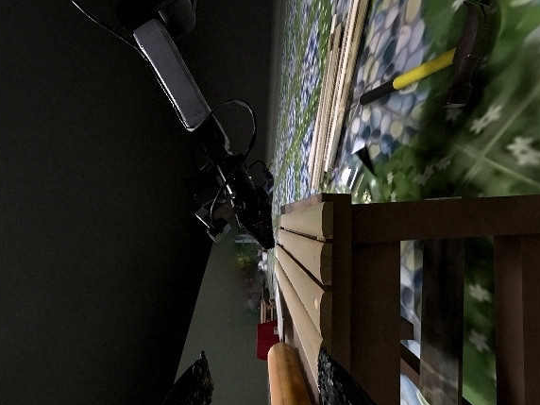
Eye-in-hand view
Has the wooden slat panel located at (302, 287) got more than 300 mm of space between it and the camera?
No
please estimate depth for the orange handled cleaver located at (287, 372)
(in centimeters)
Approximately 16.8 cm
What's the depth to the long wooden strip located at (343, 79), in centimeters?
Approximately 69.8 cm
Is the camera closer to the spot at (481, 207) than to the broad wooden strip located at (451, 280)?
Yes
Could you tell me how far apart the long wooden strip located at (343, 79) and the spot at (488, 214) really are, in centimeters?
Approximately 69.3 cm
